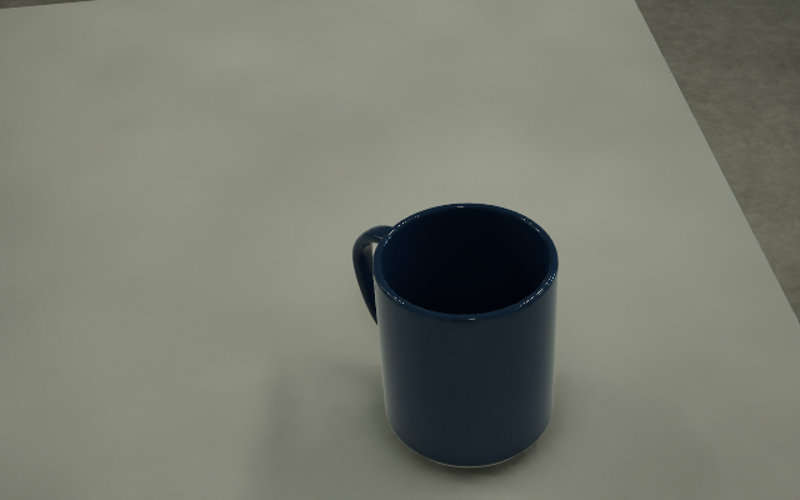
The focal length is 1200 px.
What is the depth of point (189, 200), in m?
0.722
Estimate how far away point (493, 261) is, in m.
0.559
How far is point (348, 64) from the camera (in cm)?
83.9
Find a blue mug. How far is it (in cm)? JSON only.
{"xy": [465, 278], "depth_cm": 56.9}
